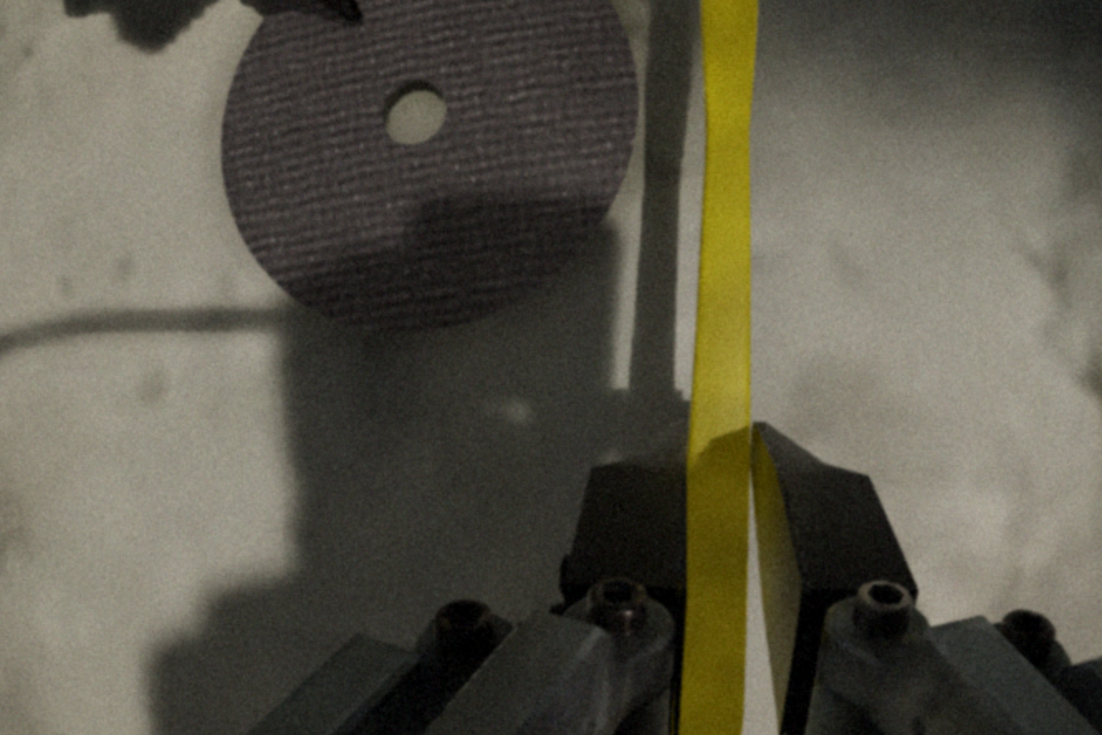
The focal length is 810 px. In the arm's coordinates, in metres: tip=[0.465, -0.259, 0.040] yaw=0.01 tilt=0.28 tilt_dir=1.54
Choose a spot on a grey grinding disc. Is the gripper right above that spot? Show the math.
Grey grinding disc: at (495, 242)
Spot straight below the gripper: (702, 405)
Error right in the image ≈ -0.048 m
Error up in the image ≈ 0.036 m
Image right, in the arm's axes = (cos(yaw), sin(yaw)) = (cos(0.01), sin(0.01)) = (1.000, 0.010)
Image up, in the arm's axes = (-sin(yaw), cos(yaw)) = (-0.010, 1.000)
Move = error right × image right + error up × image up = -0.048 × (1.000, 0.010) + 0.036 × (-0.010, 1.000) = (-0.048, 0.036) m
Goal = tip + move = (0.465, -0.259) + (-0.048, 0.036) = (0.417, -0.223) m
Distance to move = √((-0.048)² + 0.036²) = 0.060 m
Lined up (within 0.02 m)? 0.060 ≥ 0.02, so no
